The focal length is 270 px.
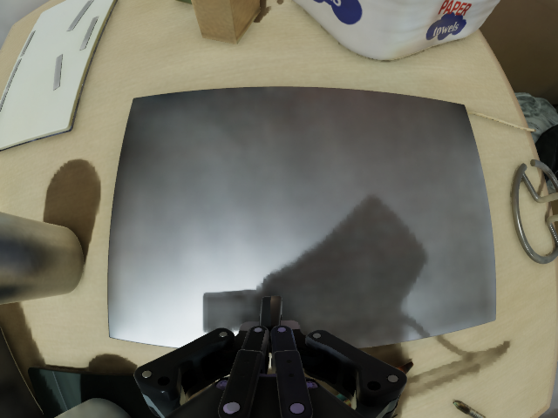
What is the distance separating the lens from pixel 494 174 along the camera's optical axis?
0.800ft

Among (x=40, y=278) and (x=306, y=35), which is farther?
(x=306, y=35)

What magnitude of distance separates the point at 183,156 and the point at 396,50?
244 mm

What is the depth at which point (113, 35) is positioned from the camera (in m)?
0.272

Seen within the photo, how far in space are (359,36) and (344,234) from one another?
20.4 centimetres

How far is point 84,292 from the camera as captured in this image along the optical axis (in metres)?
0.218

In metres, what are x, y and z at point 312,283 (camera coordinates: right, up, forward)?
(0.024, -0.054, 0.194)

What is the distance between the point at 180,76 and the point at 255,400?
292 mm

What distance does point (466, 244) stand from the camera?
0.200 m

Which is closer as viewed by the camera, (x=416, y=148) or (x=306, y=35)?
(x=416, y=148)

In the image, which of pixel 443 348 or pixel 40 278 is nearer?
pixel 40 278

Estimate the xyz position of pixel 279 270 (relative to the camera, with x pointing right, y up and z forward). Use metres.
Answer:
(0.000, -0.045, 0.195)

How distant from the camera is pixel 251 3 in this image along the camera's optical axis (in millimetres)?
242

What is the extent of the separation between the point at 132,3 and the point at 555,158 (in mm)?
1048

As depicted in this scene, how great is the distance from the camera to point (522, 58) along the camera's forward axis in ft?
1.448

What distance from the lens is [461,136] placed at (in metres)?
0.224

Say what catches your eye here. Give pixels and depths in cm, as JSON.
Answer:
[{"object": "silver holder", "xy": [543, 260], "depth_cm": 21.8}, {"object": "flat white rectangle", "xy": [48, 90], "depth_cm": 24.6}, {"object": "dark grey laptop", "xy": [280, 220], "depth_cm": 20.4}]

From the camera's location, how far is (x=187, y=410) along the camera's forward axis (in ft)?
0.277
